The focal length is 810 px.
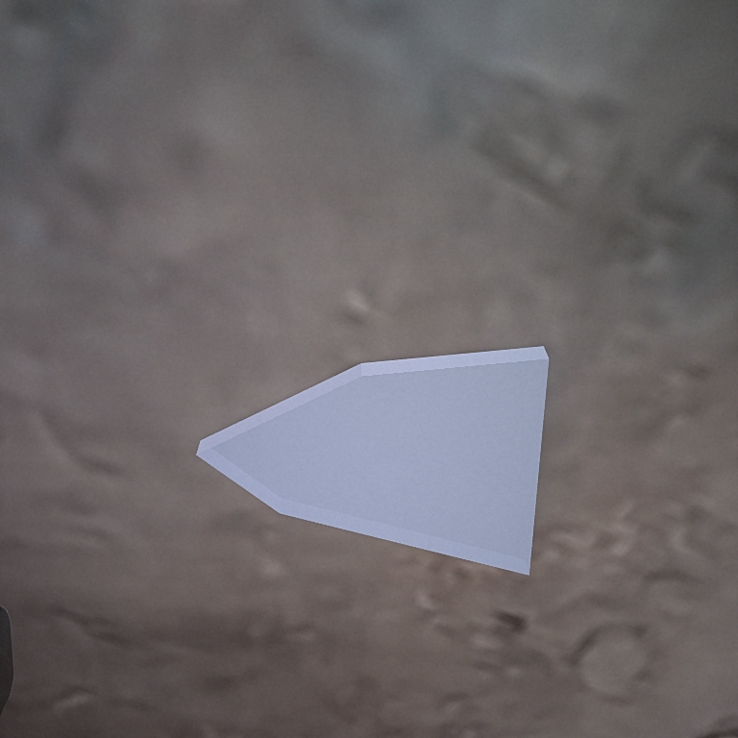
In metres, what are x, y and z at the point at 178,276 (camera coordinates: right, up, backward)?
(-0.035, 0.017, -0.148)

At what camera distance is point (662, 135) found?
0.136 metres

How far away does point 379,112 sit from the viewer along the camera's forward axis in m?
0.134

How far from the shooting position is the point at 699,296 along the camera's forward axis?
0.495ft

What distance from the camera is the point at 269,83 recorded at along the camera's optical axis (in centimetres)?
13.1

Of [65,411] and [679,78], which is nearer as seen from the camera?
[679,78]

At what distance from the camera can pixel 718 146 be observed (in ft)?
0.450

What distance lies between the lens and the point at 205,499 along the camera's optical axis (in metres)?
0.173

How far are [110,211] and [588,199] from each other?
0.273 ft

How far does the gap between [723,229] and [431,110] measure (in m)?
0.056

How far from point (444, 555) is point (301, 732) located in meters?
0.069

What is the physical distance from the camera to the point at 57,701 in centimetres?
20.3

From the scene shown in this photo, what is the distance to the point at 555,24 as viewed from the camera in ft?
0.418

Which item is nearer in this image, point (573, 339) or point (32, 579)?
point (573, 339)

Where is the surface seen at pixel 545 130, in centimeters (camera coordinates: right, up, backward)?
(2.9, 4.0, -13.6)

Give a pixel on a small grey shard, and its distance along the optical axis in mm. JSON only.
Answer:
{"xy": [444, 423], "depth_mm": 157}

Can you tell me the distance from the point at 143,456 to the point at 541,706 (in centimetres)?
12.0

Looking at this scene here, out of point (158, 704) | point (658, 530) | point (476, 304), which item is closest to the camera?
point (476, 304)
